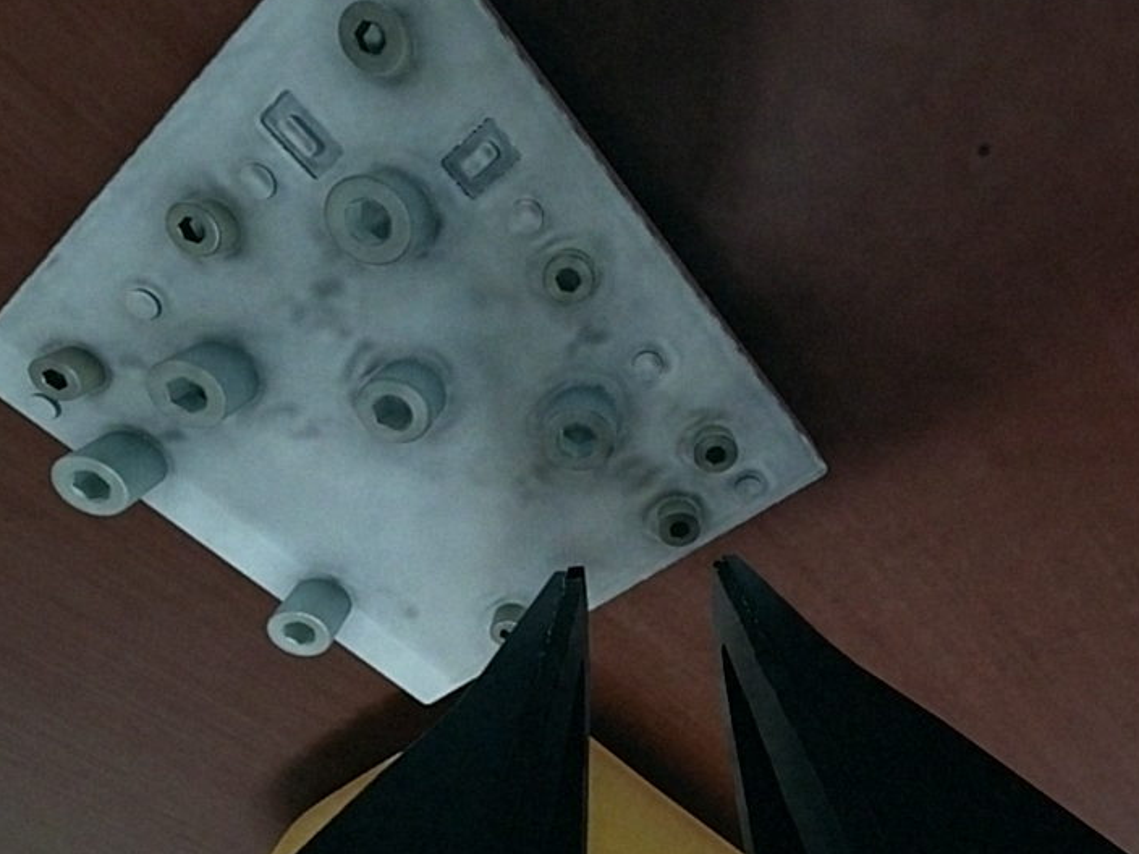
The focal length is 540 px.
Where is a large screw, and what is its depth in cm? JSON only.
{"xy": [571, 431], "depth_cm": 9.4}
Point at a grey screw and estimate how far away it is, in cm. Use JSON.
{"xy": [211, 235], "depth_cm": 8.0}
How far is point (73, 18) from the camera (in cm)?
10.3
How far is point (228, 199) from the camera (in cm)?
8.3
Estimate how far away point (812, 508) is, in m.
0.149
